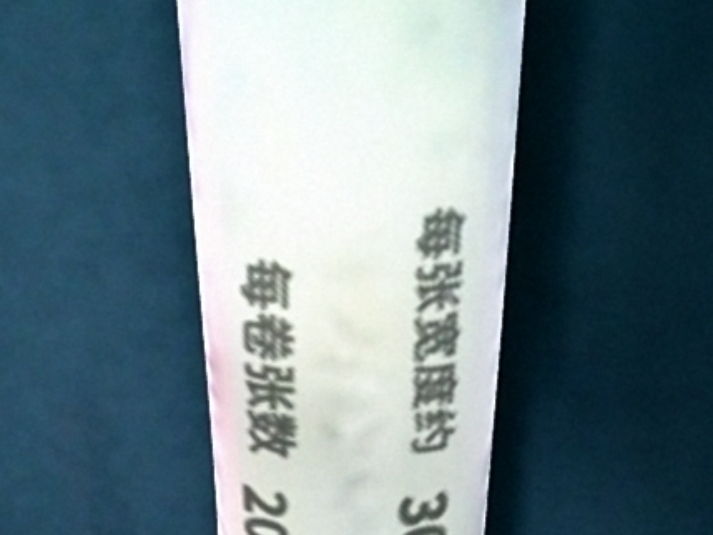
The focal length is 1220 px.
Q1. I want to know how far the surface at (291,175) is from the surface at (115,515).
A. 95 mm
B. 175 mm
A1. A

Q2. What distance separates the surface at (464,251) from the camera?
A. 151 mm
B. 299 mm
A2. A

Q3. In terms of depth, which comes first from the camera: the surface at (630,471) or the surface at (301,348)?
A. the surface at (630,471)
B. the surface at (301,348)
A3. B

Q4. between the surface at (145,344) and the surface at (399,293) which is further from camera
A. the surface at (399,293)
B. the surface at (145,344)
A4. B

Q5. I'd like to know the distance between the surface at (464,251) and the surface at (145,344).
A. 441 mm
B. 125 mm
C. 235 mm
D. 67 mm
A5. D

